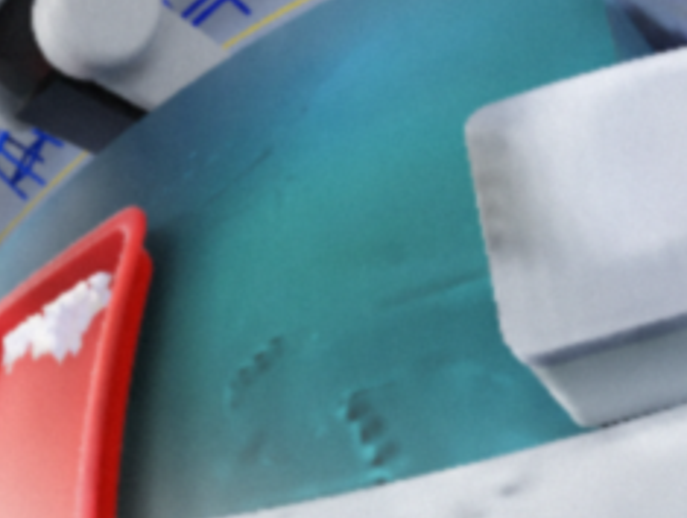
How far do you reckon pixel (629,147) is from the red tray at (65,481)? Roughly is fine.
35 cm
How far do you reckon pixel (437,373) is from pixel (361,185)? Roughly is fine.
11 cm
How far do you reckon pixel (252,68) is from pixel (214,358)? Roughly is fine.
24 cm
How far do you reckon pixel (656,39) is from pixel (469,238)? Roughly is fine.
11 cm
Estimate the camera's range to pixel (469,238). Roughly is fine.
21 cm
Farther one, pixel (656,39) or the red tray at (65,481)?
The red tray at (65,481)
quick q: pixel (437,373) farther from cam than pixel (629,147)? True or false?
True
